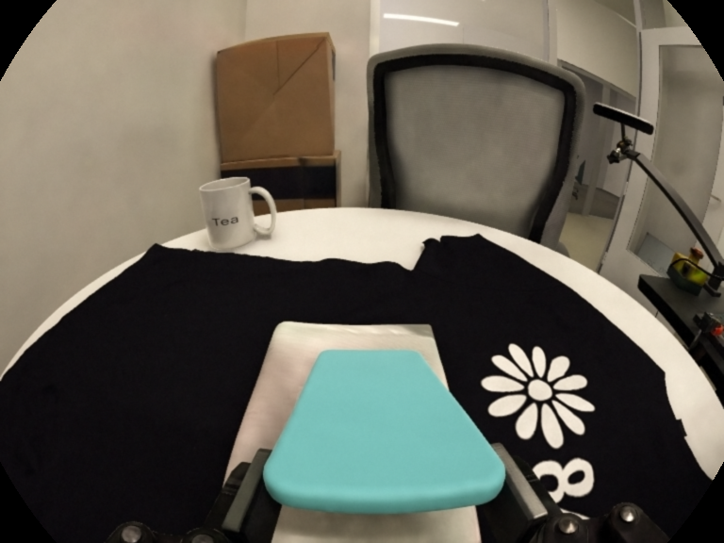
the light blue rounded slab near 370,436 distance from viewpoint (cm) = 8.3
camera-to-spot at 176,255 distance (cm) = 37.4
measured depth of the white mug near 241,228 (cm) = 39.5
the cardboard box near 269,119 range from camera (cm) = 105.5
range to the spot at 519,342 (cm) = 23.4
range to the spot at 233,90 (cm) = 96.5
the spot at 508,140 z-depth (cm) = 42.3
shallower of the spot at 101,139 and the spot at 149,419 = spot at 149,419
